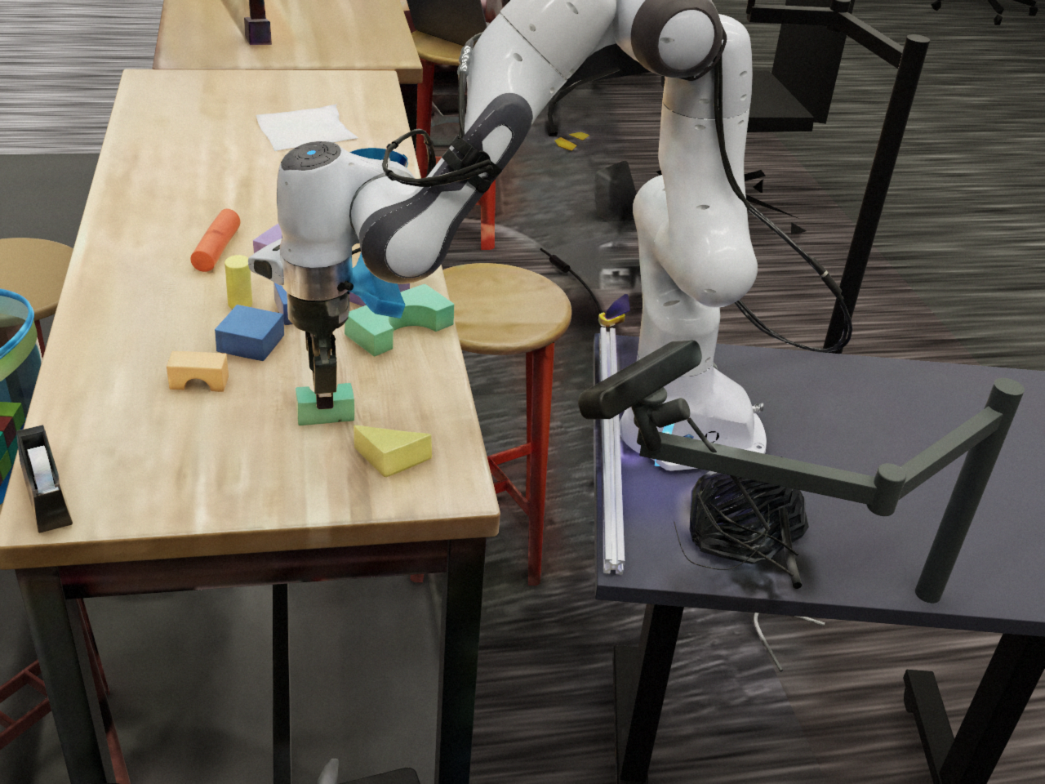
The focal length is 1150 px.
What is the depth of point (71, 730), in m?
1.55
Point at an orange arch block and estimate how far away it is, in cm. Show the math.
Pixel: (203, 362)
Edges: (166, 369), (228, 372)
Size in the image = √((228 − 166)² + (372 − 369)²) = 62 px
Physical size ≈ 8.4 cm
Depth = focal length × physical size / size in the image = 1150 × 8.4 / 62 = 155.8 cm
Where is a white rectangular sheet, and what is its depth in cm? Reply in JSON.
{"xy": [329, 124], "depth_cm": 235.3}
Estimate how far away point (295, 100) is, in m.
2.45
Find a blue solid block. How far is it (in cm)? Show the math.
Pixel: (253, 331)
Edges: (217, 326), (280, 339)
Size in the image = √((280 − 217)² + (339 − 326)²) = 64 px
Physical size ≈ 9.4 cm
Depth = focal length × physical size / size in the image = 1150 × 9.4 / 64 = 168.9 cm
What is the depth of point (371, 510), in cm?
142.3
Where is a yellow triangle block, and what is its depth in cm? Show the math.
Pixel: (392, 447)
Edges: (355, 449), (431, 458)
Size in the image = √((431 − 355)² + (458 − 449)²) = 77 px
Physical size ≈ 10.2 cm
Depth = focal length × physical size / size in the image = 1150 × 10.2 / 77 = 152.3 cm
